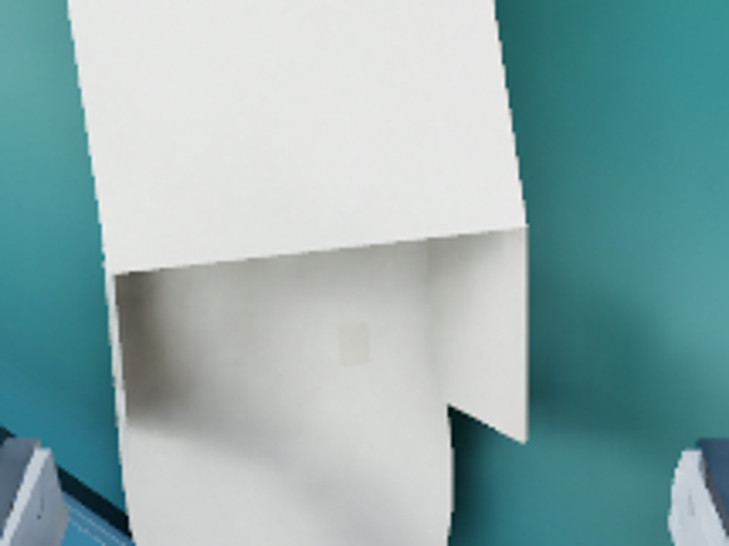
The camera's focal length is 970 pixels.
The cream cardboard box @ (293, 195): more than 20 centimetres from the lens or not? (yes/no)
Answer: No
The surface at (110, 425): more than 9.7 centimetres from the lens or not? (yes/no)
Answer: Yes
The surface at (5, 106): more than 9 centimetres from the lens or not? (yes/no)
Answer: Yes
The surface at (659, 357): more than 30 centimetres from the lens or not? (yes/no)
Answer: No
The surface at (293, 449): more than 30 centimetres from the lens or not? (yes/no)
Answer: No
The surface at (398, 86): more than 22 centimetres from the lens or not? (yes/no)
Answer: No
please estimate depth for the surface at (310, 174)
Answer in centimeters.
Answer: 15 centimetres
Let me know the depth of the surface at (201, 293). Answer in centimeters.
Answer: 20 centimetres
